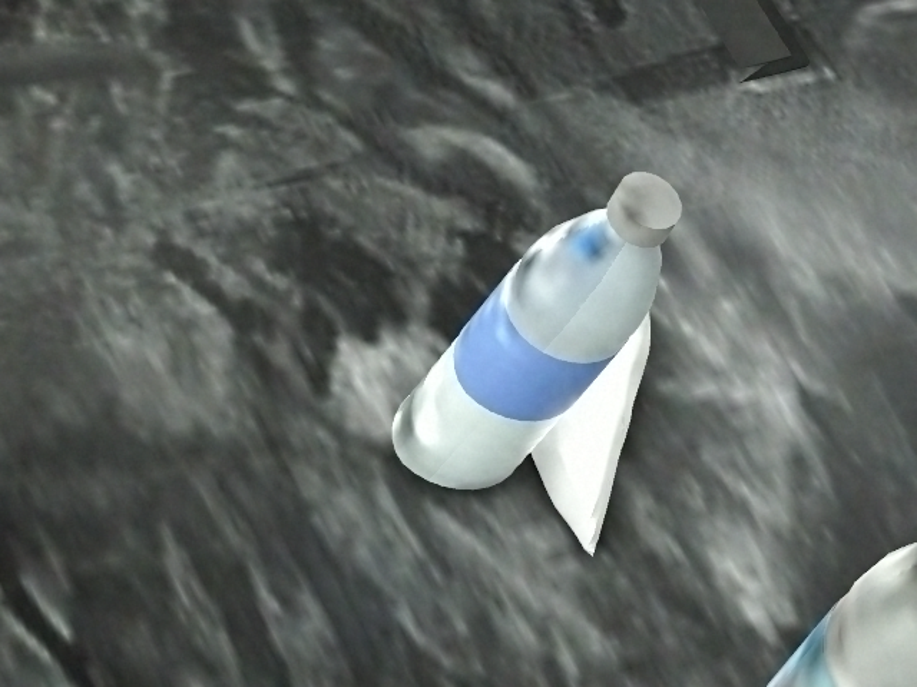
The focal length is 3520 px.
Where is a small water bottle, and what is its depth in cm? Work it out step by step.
Location: (540, 319)
Edges: (494, 290), (598, 374)
Apparent span = √((598 - 494)² + (374 - 290)²) = 134 px
Actual span ≈ 6.0 cm
Distance from the camera = focal length · actual span / apparent span = 3520 · 6.0 / 134 = 157.6 cm
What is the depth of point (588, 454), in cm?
164.6
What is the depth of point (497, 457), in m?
1.617
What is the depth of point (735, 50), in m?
1.874
